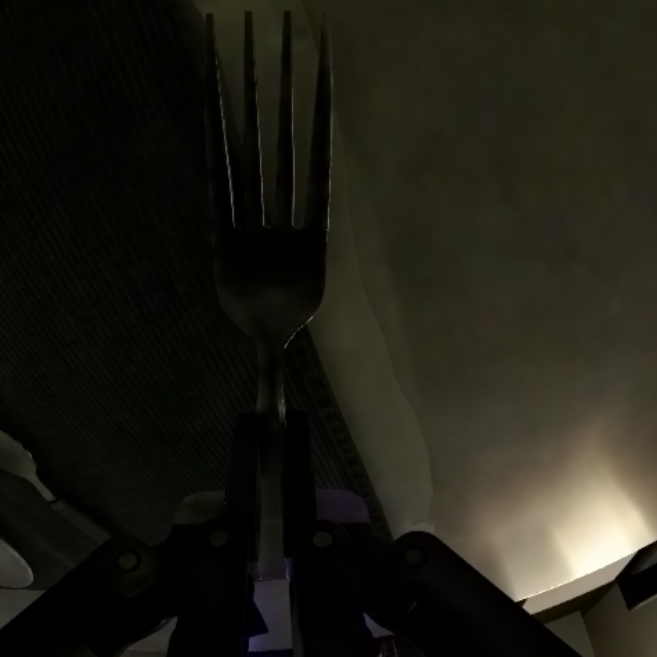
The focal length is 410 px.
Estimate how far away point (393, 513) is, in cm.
20.5
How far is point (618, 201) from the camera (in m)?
0.101
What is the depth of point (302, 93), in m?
0.092
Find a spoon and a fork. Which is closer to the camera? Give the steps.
Spoon: pixel (2, 447), depth ≈ 17.0 cm
Fork: pixel (280, 264), depth ≈ 9.0 cm
Compare the depths: 9.0 < 17.0
Closer to the camera: fork
